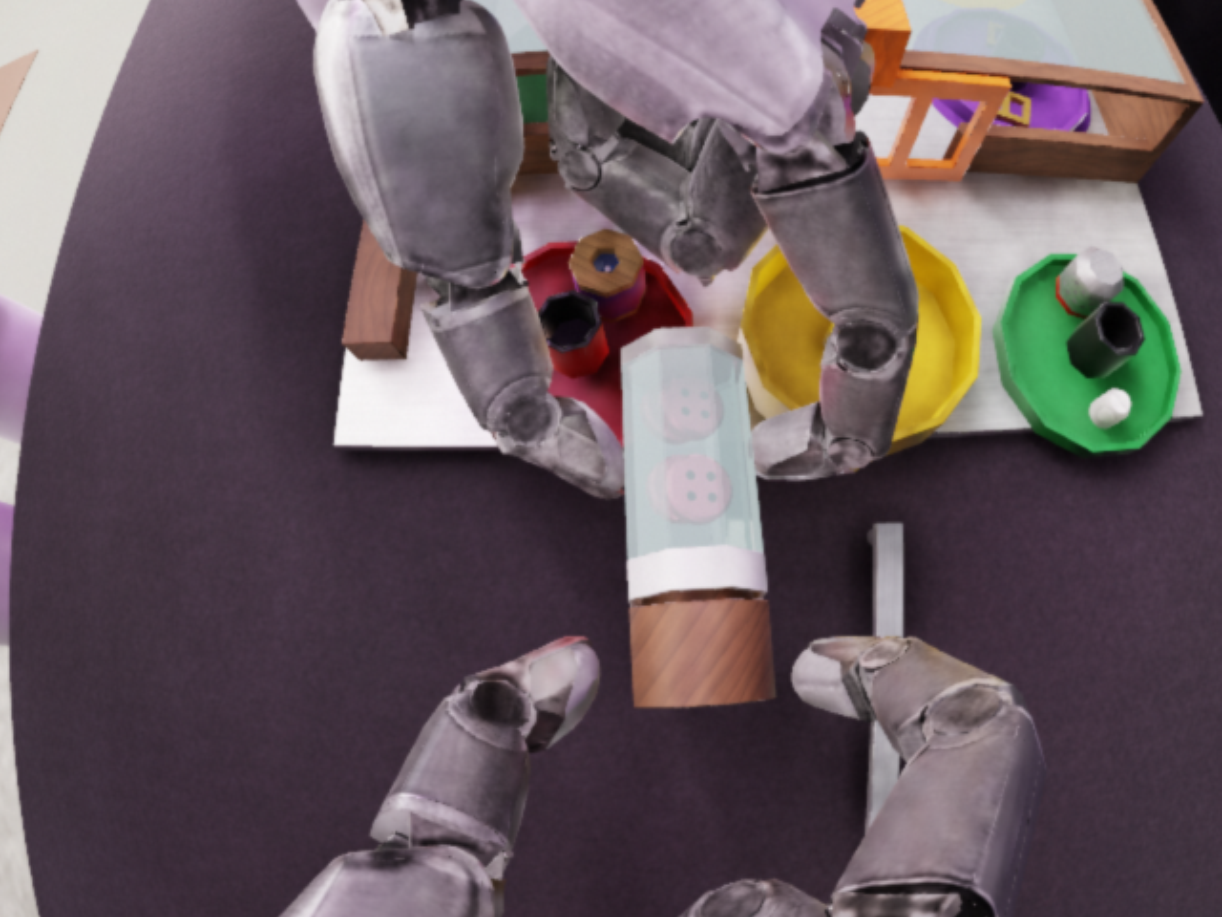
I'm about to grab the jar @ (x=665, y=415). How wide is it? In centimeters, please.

approximately 3.0 cm

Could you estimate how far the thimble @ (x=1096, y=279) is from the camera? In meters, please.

approximately 0.221 m

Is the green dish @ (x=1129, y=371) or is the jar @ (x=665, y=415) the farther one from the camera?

the green dish

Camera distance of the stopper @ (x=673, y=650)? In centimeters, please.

approximately 14.0 cm

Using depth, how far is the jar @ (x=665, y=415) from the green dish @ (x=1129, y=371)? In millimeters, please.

approximately 177 mm

